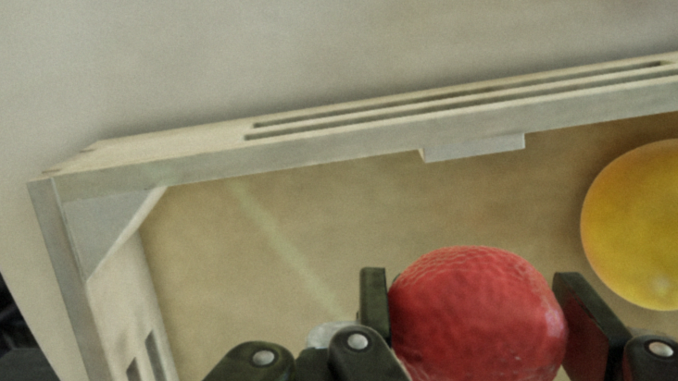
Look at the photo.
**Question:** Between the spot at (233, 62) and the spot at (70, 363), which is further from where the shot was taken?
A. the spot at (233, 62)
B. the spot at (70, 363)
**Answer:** B.

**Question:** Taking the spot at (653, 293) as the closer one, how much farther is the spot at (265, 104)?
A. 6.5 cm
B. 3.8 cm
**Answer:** B.

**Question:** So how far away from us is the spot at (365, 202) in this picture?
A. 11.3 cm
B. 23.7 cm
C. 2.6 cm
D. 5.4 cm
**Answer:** B.

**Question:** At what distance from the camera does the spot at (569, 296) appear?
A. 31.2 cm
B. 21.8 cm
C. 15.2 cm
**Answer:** C.

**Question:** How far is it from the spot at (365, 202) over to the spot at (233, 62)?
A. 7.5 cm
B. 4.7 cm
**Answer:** A.

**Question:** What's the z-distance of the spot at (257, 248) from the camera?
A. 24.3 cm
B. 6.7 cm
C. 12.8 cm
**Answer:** A.

